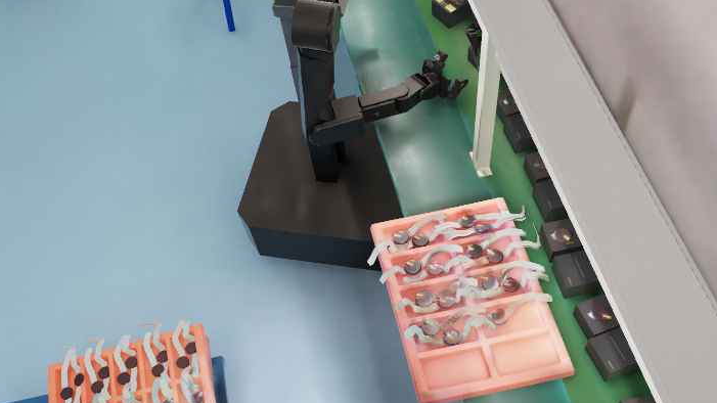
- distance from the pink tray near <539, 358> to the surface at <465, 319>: 0.20 m.
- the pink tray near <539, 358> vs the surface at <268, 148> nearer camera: The pink tray near <539, 358>.
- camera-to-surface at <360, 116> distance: 2.10 m.
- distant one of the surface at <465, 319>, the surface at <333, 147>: The surface at <333, 147>.
